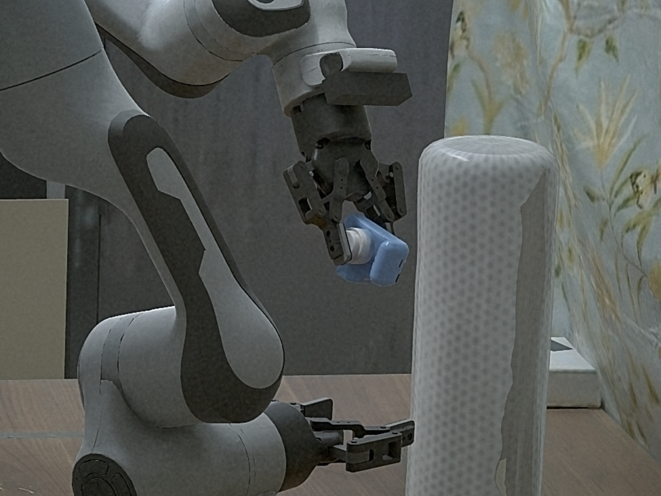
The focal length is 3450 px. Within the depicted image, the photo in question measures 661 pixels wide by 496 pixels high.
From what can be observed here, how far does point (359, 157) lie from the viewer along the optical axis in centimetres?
344.5

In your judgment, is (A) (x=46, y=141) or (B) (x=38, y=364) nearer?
(A) (x=46, y=141)

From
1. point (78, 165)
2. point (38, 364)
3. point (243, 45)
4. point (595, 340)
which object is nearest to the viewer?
point (78, 165)

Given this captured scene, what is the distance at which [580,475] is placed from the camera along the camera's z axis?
360.7 centimetres

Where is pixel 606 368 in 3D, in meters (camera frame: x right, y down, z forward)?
(0.303, 0.132, 3.789)

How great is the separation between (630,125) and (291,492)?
516 millimetres

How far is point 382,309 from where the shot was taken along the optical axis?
5226mm

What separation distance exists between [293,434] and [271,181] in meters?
2.291

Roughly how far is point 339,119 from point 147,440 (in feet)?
2.422

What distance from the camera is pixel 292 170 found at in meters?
3.394

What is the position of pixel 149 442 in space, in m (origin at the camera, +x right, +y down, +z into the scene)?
(-0.144, 0.155, 2.750)

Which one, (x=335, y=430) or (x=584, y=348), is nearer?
(x=335, y=430)

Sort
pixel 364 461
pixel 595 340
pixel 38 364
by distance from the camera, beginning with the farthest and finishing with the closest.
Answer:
pixel 38 364 > pixel 595 340 > pixel 364 461

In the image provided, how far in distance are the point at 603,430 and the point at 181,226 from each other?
1.175 m

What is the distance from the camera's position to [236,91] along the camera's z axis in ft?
16.720

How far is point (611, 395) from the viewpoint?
3.803 meters

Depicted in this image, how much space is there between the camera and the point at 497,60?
159.49 inches

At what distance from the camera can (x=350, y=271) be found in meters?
3.412

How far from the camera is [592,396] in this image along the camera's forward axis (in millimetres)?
3851

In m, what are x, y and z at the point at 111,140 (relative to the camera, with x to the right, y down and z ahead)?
(-0.171, -0.084, 2.690)

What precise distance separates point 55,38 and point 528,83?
136.9 cm

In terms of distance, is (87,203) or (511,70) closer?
(511,70)

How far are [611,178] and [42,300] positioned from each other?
1.623 m
